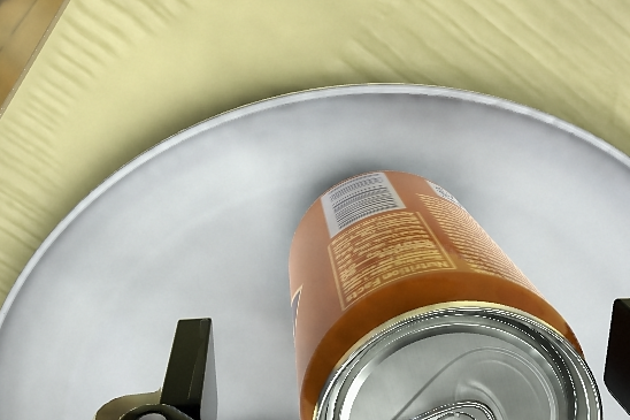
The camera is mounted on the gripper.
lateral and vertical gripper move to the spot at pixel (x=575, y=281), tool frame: right by 70 mm, down by 17 mm
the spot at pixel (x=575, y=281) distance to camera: 242 mm
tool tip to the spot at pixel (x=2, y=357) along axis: 60 mm
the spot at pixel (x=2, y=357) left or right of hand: left
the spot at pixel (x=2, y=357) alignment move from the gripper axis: left by 115 mm, down by 40 mm
